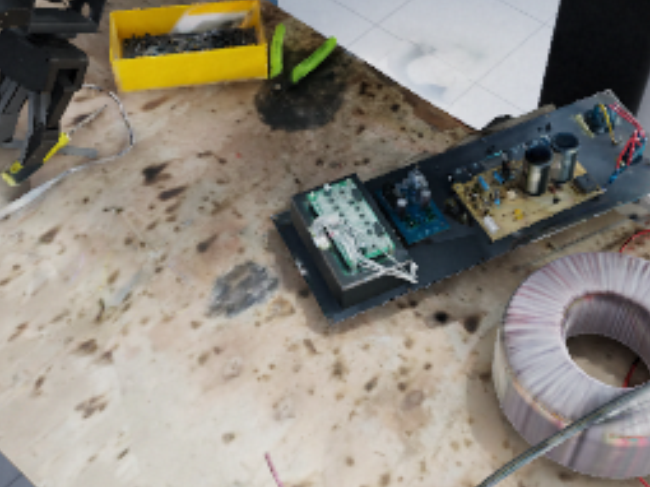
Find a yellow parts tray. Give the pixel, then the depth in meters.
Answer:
(126, 75), 1.151 meters

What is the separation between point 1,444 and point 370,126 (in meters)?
0.532

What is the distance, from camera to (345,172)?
3.630 ft

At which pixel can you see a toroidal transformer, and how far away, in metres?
(546, 378), 0.857 metres

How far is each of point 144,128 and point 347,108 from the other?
0.794 feet

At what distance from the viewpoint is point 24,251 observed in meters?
1.041

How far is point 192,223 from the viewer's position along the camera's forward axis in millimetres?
1064

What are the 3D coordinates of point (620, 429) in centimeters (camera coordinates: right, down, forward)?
(25.1, 15.7, 82.6)

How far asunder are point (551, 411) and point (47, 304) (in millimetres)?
512

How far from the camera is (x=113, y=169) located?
110.5 cm

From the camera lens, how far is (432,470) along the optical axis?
2.934 ft

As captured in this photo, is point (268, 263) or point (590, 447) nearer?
point (590, 447)

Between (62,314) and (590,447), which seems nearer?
(590,447)

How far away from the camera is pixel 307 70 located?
118.3 centimetres

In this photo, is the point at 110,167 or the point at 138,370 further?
the point at 110,167

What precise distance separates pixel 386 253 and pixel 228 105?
33.0 cm

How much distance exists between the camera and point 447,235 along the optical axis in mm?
1024

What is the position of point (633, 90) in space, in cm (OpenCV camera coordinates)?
(41.1, -20.4, 127.5)

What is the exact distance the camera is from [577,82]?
133.7 cm
